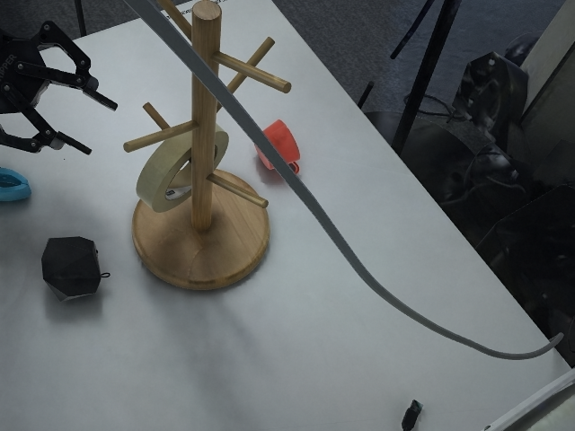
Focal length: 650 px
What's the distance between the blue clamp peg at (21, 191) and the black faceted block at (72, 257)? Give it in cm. ~13 centimetres
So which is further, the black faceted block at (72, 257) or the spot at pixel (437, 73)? Farther: the spot at pixel (437, 73)
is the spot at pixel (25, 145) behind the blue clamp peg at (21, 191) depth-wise Nope.
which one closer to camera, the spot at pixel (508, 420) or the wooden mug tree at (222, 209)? The spot at pixel (508, 420), it seems.
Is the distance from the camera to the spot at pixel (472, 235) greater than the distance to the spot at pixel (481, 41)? Nope.
